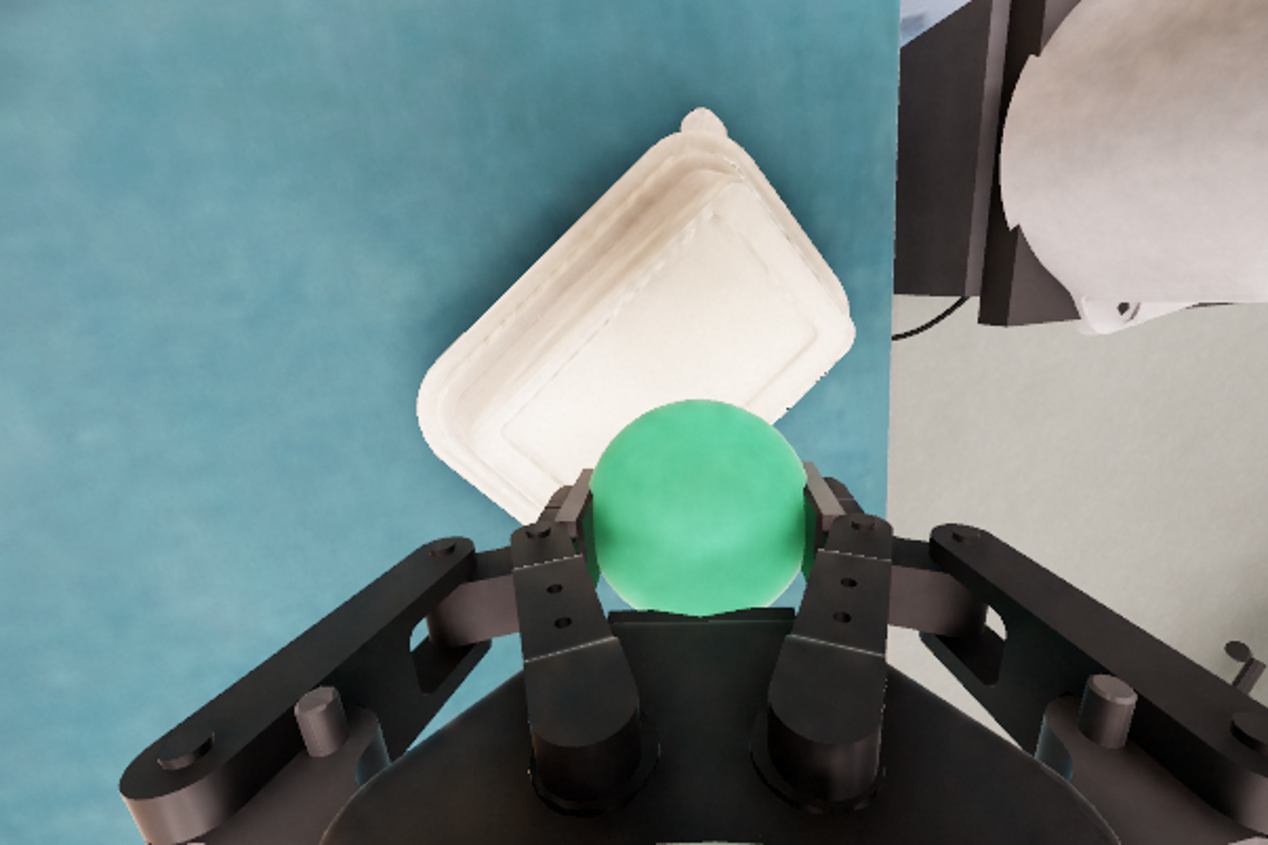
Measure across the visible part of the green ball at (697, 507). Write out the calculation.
Real size ≈ 5.1 cm
Opposite edges: (592, 507), (805, 507)
Size in pixels = 805 − 592 = 213 px
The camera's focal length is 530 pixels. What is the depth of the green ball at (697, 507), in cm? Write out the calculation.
Depth = focal length × real size / size in pixels = 530 × 5.1 / 213 = 12.7 cm
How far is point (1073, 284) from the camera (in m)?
0.270
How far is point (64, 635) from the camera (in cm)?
23.3
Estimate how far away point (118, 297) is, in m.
0.204
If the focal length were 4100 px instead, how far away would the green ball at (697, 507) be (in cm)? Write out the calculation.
Depth = focal length × real size / size in pixels = 4100 × 5.1 / 213 = 98.2 cm
